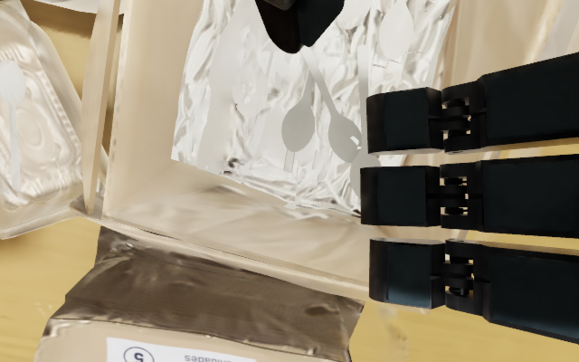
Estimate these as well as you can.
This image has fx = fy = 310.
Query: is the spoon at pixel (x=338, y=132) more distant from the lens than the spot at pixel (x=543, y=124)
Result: Yes
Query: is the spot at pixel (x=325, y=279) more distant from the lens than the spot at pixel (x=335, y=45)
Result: No
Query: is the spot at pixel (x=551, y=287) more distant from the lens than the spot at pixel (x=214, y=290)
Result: No
